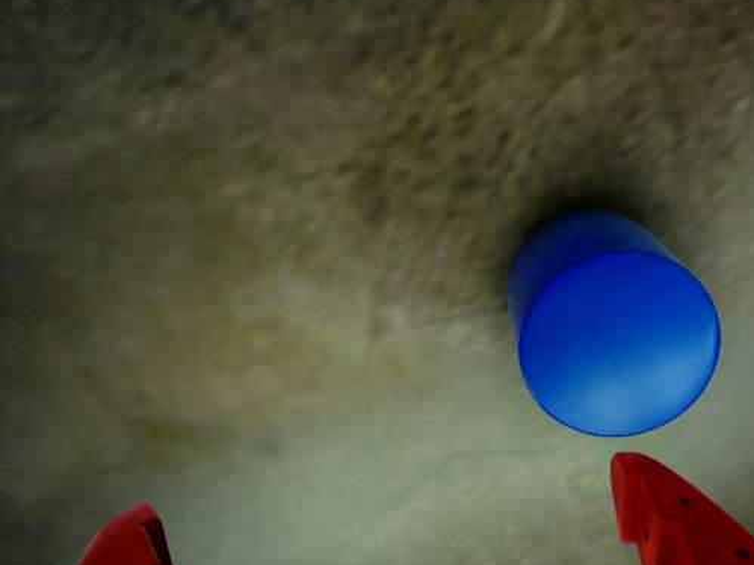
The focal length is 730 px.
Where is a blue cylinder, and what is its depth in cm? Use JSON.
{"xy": [620, 333], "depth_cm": 13.0}
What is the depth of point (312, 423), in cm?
17.2
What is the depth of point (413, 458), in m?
0.18
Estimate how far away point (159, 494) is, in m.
0.18
